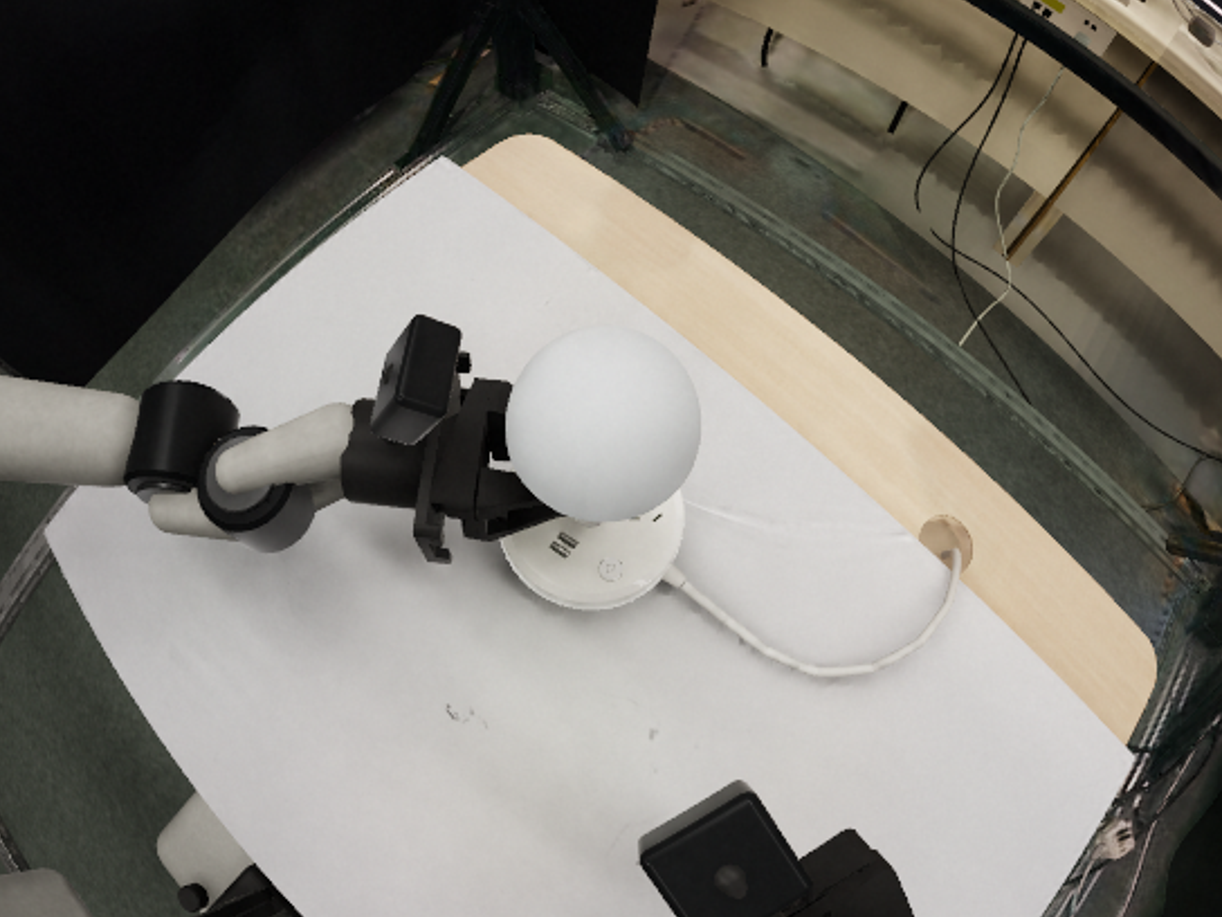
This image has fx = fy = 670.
shallower of the white desk lamp at column 589, row 394 and the white lamp power cord: The white desk lamp
the white desk lamp at column 589, row 394 span across: 0.08 m
